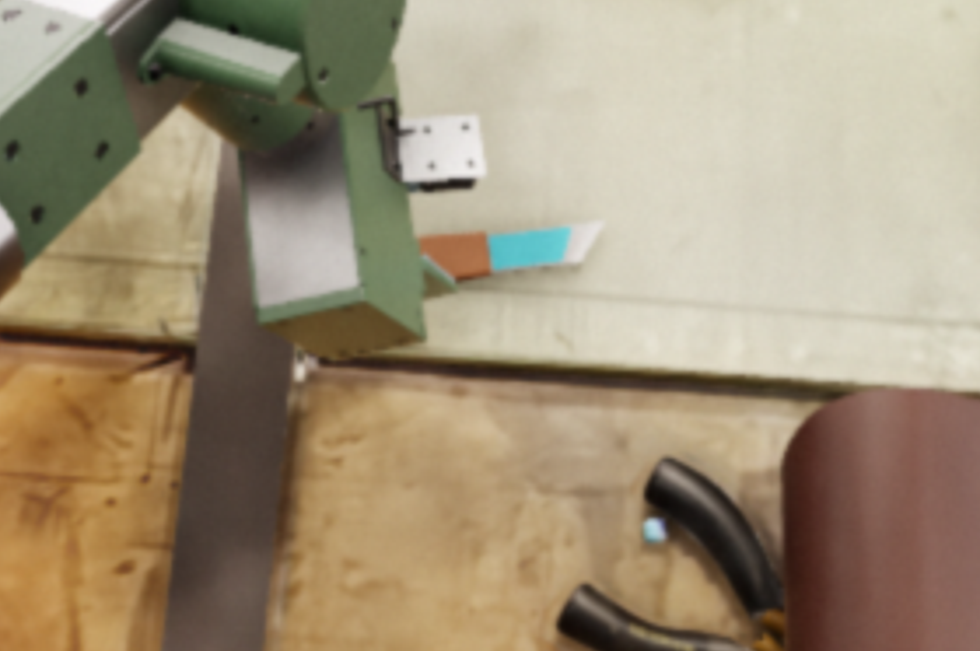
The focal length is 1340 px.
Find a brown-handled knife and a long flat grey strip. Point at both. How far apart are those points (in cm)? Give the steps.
Brown-handled knife: at (512, 250), depth ≈ 68.6 cm
Long flat grey strip: at (232, 547), depth ≈ 64.9 cm
Offset across the image ≈ 20.1 cm
Depth offset = 68.6 - 64.9 = 3.7 cm
Distance = √(offset across the image² + depth offset²) = √(20.1² + 3.7²) = 20.4 cm
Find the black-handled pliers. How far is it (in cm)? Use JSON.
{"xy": [691, 498], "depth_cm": 66.7}
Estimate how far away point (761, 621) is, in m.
0.675
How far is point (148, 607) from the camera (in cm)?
66.6
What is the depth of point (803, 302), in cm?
69.3
